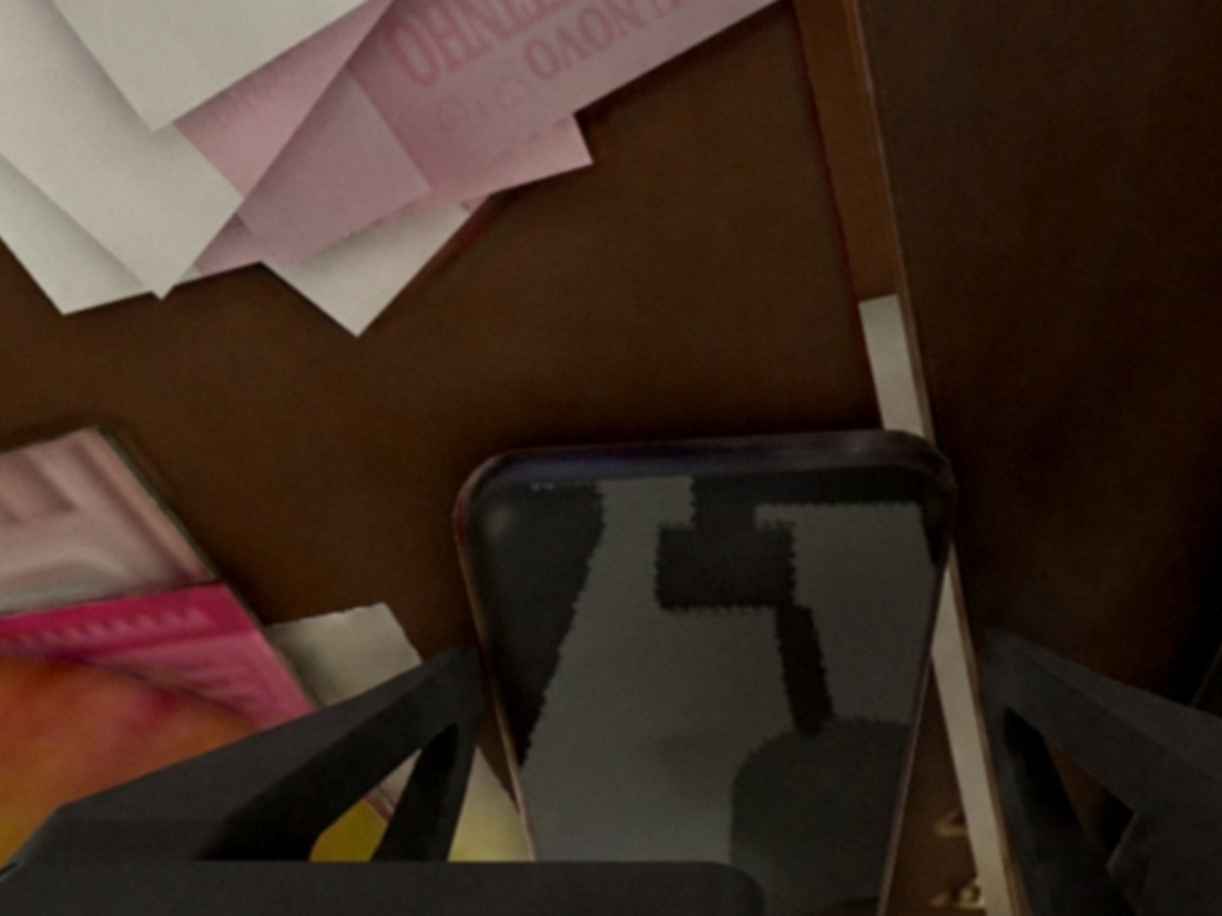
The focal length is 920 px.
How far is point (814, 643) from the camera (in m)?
0.155
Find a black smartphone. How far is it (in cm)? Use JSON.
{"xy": [749, 640], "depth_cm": 15.5}
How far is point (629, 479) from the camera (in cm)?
13.6
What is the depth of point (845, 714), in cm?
16.6
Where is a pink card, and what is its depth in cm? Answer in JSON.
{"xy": [244, 672], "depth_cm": 16.4}
